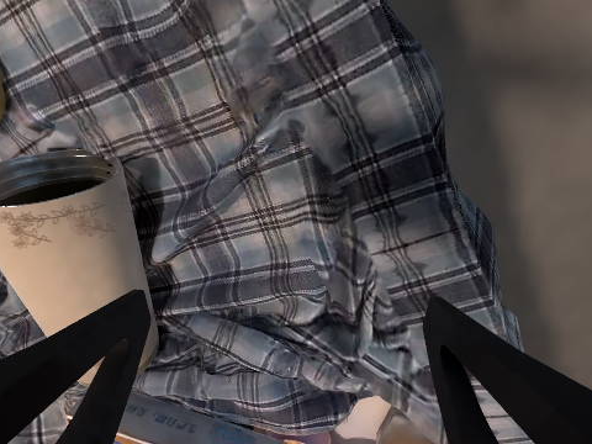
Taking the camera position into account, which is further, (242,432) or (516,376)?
(242,432)

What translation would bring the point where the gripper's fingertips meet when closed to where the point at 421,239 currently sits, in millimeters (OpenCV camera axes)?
(82, -16, 110)

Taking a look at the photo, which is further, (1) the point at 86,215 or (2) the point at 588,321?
(2) the point at 588,321

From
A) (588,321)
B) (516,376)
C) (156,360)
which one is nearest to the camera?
(516,376)

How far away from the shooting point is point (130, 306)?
10.4 cm

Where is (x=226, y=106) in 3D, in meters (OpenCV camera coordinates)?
(-0.042, -0.070, 0.221)

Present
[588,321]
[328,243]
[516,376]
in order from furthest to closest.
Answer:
[588,321]
[328,243]
[516,376]

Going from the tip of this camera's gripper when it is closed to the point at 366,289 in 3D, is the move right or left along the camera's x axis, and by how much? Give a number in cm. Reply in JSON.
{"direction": "right", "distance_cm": 5.2}

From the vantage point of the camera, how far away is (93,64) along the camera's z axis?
0.231m

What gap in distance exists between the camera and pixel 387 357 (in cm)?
26.8

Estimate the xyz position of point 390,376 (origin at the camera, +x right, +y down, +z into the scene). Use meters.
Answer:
(0.075, 0.122, 0.280)

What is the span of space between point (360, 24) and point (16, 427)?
0.198 meters

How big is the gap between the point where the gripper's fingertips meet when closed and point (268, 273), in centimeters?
15.6

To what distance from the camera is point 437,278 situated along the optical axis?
0.233 meters

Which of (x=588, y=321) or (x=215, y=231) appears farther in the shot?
(x=588, y=321)

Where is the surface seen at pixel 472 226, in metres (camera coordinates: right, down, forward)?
(0.132, 0.003, 0.261)

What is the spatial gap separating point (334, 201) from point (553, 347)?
1.284 meters

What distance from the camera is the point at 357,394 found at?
298mm

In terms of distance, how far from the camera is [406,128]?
0.201 m

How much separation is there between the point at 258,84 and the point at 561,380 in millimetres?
197

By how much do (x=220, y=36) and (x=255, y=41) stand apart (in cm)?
2.1

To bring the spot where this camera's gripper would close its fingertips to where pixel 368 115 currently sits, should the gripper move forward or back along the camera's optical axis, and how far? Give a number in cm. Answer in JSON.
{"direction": "forward", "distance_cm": 8.8}

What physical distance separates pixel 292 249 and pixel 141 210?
0.395 ft

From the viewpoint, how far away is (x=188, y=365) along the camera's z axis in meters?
0.316

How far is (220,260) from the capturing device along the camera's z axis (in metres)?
0.286

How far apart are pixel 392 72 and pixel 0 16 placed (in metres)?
0.242

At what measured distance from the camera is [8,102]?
25.9 cm
